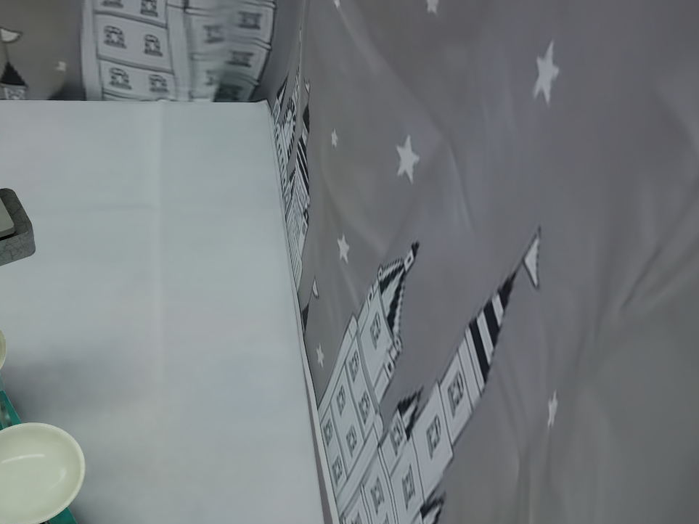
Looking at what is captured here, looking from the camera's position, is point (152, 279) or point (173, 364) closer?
point (173, 364)

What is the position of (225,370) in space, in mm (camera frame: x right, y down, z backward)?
(-102, 89, -746)

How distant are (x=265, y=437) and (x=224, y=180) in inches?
11.44

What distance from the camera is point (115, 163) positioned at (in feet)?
2.915

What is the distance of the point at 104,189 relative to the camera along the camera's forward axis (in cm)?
86.4

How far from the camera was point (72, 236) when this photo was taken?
0.820m

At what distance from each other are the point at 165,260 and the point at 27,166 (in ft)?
0.580

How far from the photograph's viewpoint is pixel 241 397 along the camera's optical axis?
2.399ft

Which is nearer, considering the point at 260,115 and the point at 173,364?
the point at 173,364

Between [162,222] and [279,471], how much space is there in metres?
0.277

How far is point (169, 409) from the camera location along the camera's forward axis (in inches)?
28.15

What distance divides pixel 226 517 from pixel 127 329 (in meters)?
0.190

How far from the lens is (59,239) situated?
81.5cm

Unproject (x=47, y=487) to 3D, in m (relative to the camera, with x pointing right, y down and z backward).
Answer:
(-0.187, 0.139, -0.563)

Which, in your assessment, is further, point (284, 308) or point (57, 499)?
point (284, 308)

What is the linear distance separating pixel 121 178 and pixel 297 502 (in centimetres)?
37.4

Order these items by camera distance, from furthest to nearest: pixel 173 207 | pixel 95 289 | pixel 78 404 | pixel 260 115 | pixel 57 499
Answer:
pixel 260 115, pixel 173 207, pixel 95 289, pixel 78 404, pixel 57 499

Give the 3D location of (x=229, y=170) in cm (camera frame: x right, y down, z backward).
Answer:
(-12.0, -9.1, -90.3)

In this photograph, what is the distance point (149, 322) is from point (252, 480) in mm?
171

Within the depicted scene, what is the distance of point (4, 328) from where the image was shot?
745mm

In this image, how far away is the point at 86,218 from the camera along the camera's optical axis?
0.837 m

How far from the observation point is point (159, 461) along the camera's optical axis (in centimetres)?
68.4

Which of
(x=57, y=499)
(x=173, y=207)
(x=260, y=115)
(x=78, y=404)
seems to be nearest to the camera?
(x=57, y=499)
